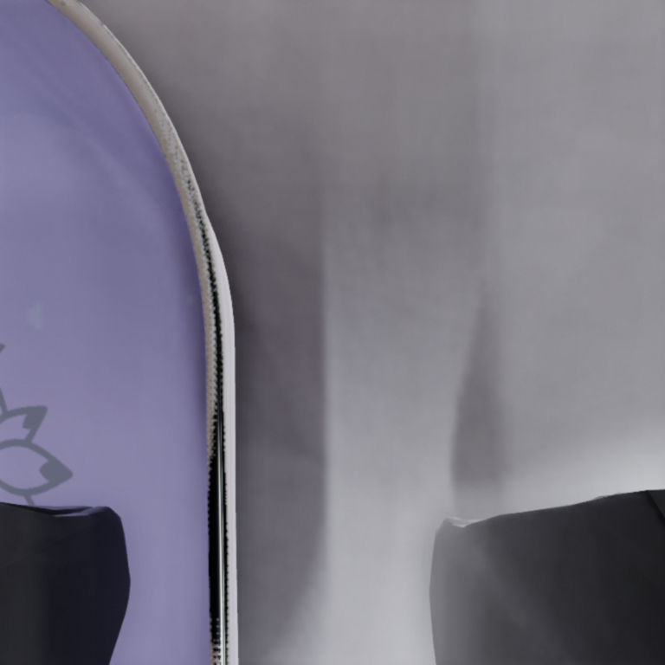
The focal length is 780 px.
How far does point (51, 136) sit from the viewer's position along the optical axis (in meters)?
0.122

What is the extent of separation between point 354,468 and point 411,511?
0.010 m

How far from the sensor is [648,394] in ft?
0.322

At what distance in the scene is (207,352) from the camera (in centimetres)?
7.9

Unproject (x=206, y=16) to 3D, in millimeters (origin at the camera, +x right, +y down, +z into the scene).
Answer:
(-19, -48, 118)

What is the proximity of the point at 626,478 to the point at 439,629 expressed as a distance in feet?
0.107

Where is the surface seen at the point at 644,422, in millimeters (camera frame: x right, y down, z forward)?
(39, 11, 98)

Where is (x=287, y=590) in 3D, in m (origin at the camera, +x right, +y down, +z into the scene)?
(-0.007, 0.039, 0.117)

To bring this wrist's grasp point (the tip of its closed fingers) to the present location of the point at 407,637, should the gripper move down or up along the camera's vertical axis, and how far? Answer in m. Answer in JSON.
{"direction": "down", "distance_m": 0.025}

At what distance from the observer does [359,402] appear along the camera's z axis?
0.367ft

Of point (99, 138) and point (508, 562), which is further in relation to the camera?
point (99, 138)

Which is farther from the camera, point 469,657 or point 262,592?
point 262,592

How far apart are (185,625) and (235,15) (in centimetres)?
9.3

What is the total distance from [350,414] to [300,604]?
0.099ft

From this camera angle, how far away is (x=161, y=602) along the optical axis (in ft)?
0.406

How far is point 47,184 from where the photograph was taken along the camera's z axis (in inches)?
5.00

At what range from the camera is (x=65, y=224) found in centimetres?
12.7

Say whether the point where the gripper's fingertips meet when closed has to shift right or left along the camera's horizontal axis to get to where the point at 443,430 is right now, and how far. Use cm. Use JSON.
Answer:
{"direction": "right", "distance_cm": 2.2}

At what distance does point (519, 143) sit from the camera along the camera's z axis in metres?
0.102

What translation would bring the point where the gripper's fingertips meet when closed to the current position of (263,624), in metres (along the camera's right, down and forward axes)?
(-0.004, 0.026, 0.032)

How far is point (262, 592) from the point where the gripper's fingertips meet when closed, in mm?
38

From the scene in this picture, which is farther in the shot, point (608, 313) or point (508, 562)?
point (608, 313)

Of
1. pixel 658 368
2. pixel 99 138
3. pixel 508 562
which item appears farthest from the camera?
pixel 99 138

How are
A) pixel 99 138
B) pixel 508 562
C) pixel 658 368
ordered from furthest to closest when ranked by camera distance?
pixel 99 138
pixel 658 368
pixel 508 562

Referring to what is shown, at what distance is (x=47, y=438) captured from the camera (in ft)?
0.429

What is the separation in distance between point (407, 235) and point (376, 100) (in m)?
0.019
